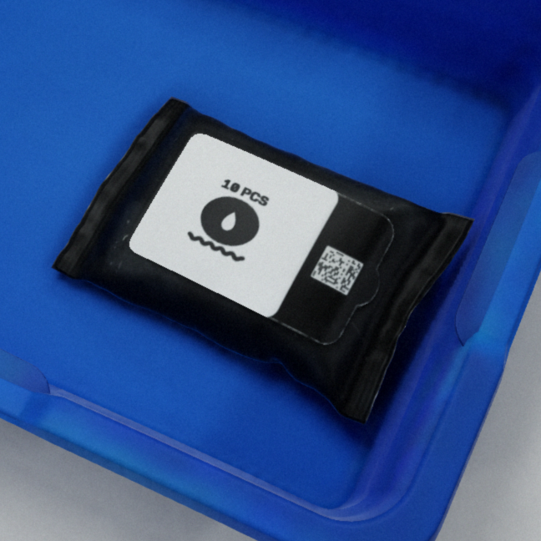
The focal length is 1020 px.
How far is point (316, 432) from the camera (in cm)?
37.0
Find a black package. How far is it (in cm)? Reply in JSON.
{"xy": [276, 288], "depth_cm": 36.4}
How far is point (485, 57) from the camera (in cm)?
41.4
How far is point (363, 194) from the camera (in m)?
0.38
